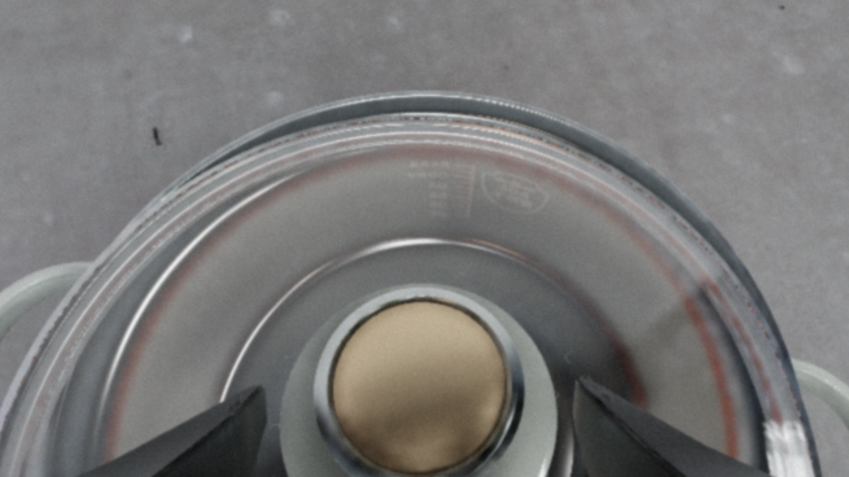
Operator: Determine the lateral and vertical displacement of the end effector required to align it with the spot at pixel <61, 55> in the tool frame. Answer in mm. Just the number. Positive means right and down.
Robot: (-240, -88)
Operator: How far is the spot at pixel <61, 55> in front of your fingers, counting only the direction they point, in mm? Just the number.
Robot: 307
